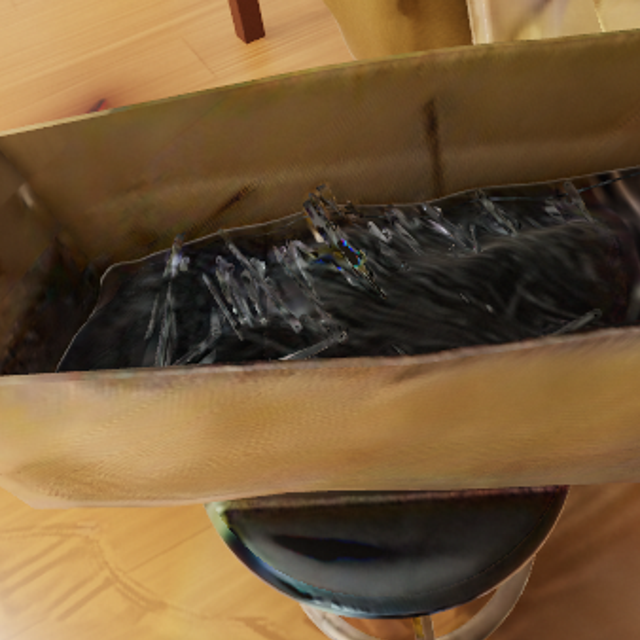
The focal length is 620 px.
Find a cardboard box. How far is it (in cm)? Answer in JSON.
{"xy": [2, 417], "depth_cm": 27.7}
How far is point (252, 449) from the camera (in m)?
0.305
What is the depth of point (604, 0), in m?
0.423
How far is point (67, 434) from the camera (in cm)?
29.3
